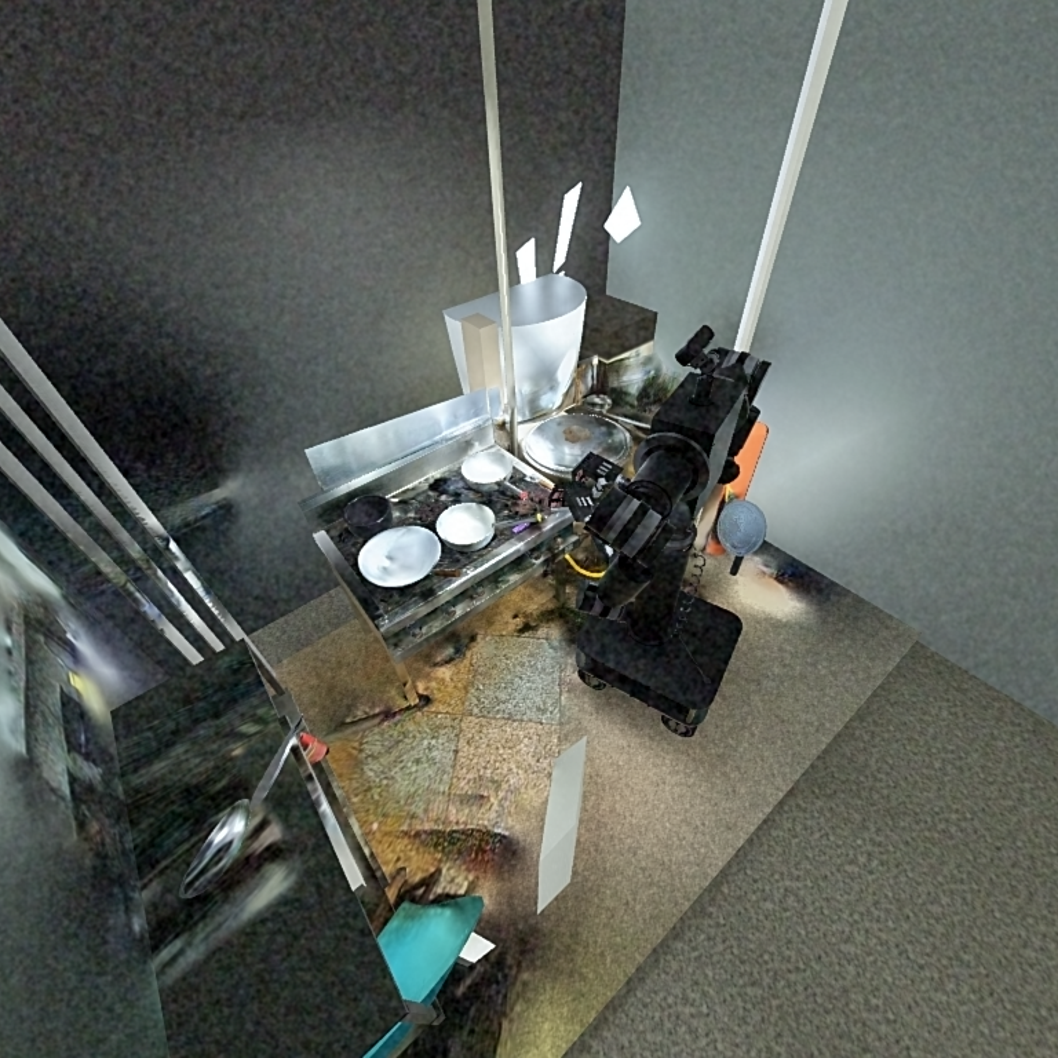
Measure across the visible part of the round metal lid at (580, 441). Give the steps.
Physical size ≈ 51.1 cm
Edges: (529, 452), (623, 432)
Size in pixels = √((623 - 529)² + (452 - 432)²) = 96 px
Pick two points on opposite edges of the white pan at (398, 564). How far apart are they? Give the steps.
Physical size ≈ 32.5 cm
Edges: (358, 563), (440, 549)
Size in pixels = √((440 - 358)² + (563 - 549)²) = 83 px
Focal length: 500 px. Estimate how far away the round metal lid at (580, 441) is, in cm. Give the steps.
Distance from the camera = focal length · physical size / size in pixels = 500 · 51.1 / 96 = 266.1 cm
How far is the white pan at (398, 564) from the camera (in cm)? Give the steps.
Distance from the camera = focal length · physical size / size in pixels = 500 · 32.5 / 83 = 195.8 cm
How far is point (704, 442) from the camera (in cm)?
132.6
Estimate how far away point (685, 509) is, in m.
1.499
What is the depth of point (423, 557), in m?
2.045
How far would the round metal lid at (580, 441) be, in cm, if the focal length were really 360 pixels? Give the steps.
Distance from the camera = focal length · physical size / size in pixels = 360 · 51.1 / 96 = 191.6 cm
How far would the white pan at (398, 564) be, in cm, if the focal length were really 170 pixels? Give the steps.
Distance from the camera = focal length · physical size / size in pixels = 170 · 32.5 / 83 = 66.6 cm
